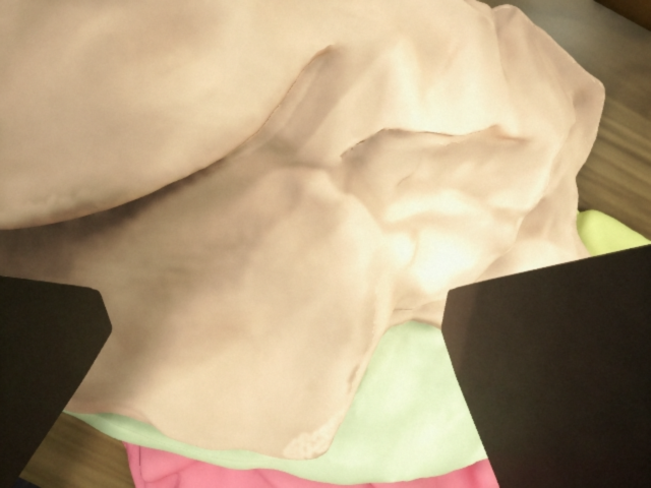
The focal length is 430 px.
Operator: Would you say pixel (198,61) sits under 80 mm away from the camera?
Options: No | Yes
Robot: No
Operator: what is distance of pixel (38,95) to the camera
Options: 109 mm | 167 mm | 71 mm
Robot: 109 mm
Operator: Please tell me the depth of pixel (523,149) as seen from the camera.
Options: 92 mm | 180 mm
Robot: 180 mm
